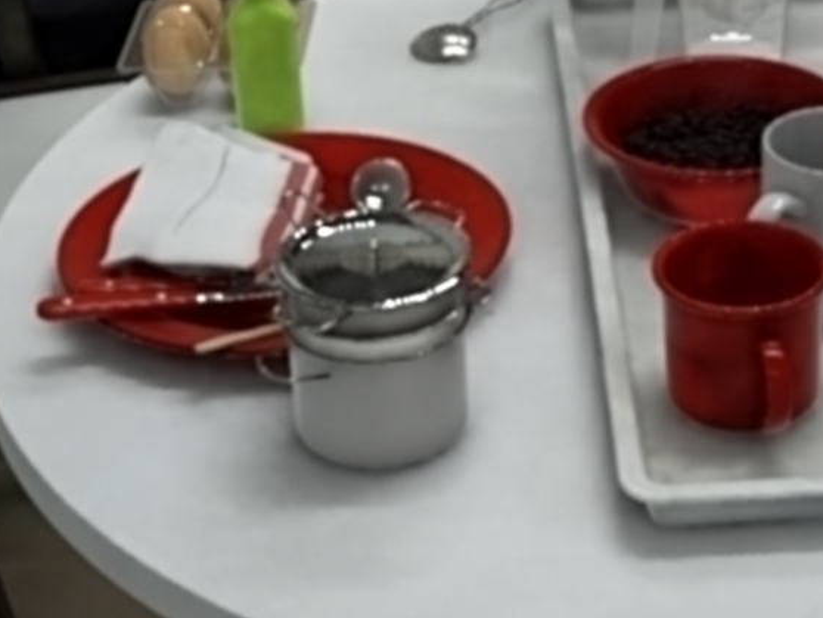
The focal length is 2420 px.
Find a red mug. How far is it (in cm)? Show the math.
Pixel: (773, 320)
Edges: (741, 220), (741, 432)
Span in the image = 432 - 220 = 212 px
True span ≈ 11.3 cm
Depth = focal length × true span / span in the image = 2420 × 11.3 / 212 = 129.0 cm
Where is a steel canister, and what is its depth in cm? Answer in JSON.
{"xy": [390, 412], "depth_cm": 120.3}
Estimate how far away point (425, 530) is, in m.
1.174
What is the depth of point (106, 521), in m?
1.180
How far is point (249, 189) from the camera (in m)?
1.420
